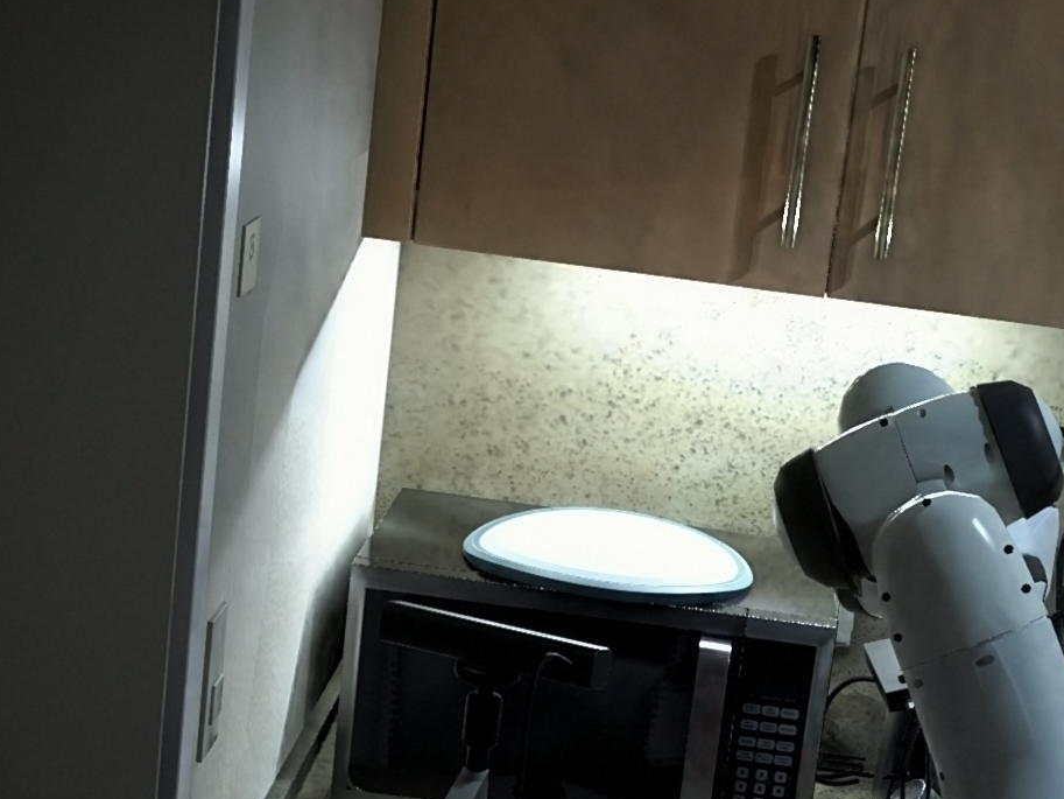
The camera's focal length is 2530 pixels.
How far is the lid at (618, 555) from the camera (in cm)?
259.2
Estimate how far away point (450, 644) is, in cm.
182.6
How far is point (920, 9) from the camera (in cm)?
240.1
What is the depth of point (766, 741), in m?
2.49
